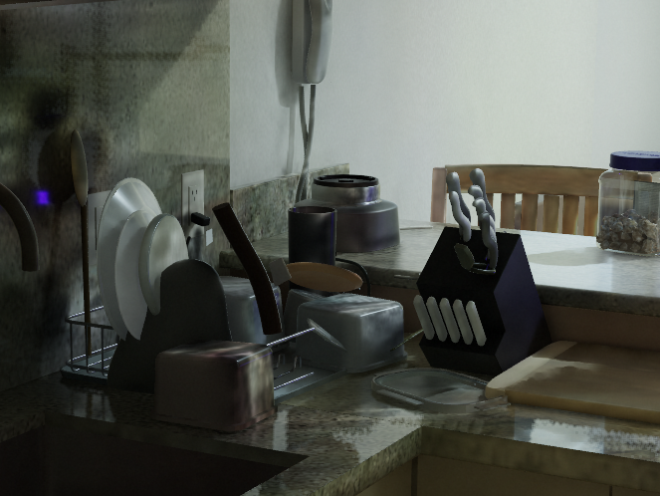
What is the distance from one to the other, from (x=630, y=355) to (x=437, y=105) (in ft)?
4.216

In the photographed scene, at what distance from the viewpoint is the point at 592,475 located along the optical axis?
201.7cm

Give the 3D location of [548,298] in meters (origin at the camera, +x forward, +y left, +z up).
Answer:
(2.495, -0.346, -0.080)

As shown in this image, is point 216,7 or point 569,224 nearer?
point 216,7

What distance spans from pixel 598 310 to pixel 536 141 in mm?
1801

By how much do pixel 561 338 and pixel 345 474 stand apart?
720 mm

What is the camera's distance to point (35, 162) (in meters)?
2.287

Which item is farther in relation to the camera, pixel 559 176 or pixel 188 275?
pixel 559 176

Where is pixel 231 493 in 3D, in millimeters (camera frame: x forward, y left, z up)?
(2055, 129, -320)

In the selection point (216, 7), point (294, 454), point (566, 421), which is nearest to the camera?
point (294, 454)

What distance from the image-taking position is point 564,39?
434.8 centimetres

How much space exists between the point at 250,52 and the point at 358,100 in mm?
458

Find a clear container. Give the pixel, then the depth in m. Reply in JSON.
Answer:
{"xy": [624, 203], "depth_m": 2.772}

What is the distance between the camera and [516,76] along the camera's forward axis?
13.253 feet

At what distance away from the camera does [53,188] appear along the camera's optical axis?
7.644ft

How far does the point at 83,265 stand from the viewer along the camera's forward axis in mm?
2361

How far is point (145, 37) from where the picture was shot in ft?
8.227

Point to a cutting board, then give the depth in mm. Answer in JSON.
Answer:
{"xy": [587, 373], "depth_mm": 2328}

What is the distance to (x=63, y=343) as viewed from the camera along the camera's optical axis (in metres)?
2.387
